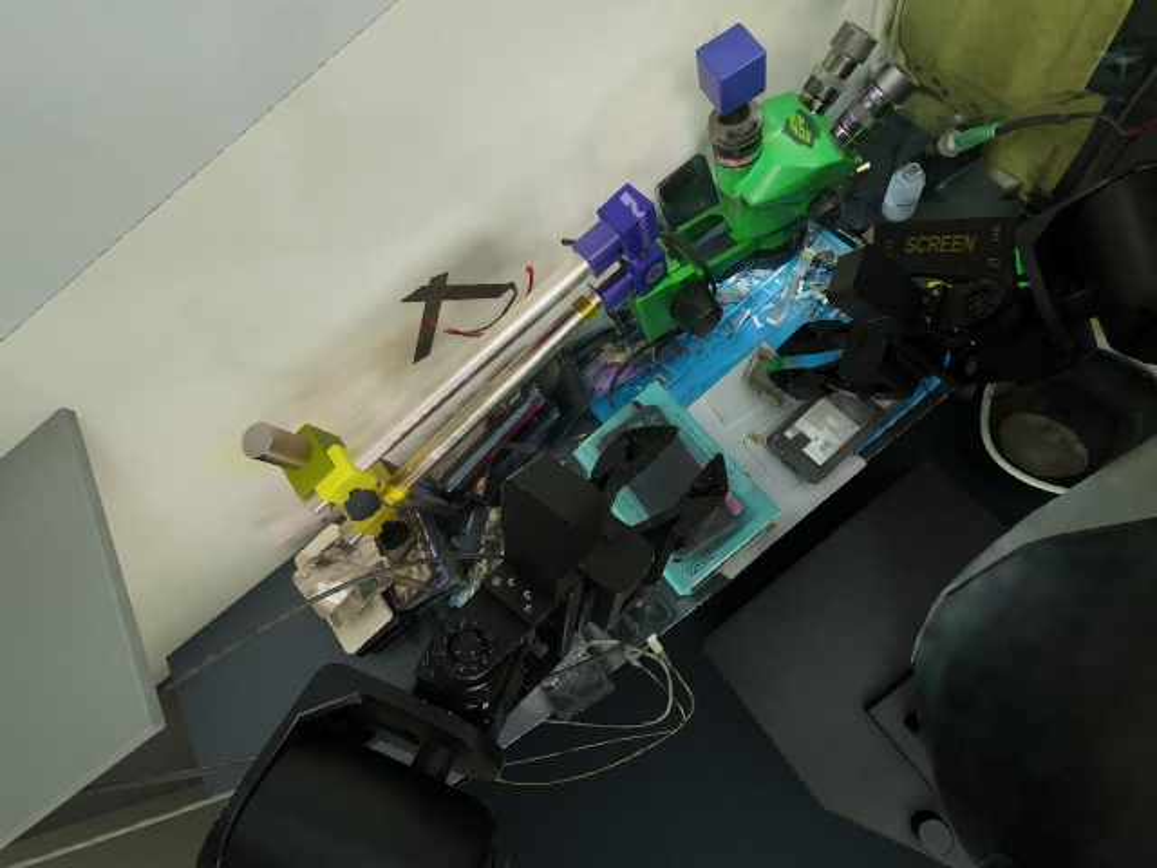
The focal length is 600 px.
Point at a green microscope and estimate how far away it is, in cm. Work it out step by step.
Location: (774, 170)
Edge pixels: (330, 506), (878, 42)
Apparent size = sqrt((878 - 330)^2 + (506 - 42)^2) = 718 px
Physical size ≈ 65.4 cm
Distance = focal length * physical size / apparent size = 600 * 65.4 / 718 = 54.7 cm
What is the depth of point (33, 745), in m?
0.410
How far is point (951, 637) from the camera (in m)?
0.286
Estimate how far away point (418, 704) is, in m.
0.304
